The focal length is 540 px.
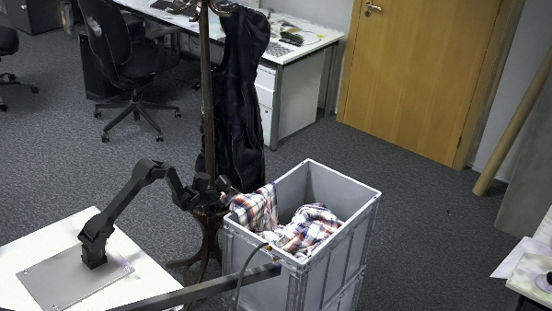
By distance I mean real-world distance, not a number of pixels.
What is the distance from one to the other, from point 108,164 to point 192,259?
4.079 ft

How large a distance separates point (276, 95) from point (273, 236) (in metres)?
1.666

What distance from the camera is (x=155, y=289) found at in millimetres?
1771

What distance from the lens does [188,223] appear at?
10.571ft

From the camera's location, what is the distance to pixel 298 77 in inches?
153.47

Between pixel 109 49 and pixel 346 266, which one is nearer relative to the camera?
pixel 346 266

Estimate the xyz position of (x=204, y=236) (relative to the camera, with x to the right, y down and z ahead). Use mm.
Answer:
(-341, 390, 2600)

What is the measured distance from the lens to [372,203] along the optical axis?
2.300 metres

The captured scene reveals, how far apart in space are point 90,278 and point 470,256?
87.67 inches

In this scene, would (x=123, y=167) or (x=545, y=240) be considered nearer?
(x=545, y=240)

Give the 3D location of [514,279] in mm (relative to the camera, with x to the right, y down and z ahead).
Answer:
(865, 448, 1980)

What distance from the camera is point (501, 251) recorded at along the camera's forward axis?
3216 millimetres

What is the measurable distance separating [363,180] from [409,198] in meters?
0.330

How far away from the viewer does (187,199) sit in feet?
6.558

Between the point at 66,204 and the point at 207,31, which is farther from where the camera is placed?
the point at 66,204

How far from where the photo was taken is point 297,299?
6.723 ft

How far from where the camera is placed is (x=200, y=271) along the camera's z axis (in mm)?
2658

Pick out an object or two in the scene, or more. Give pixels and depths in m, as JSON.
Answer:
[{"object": "crate", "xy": [347, 298], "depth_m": 2.585}]
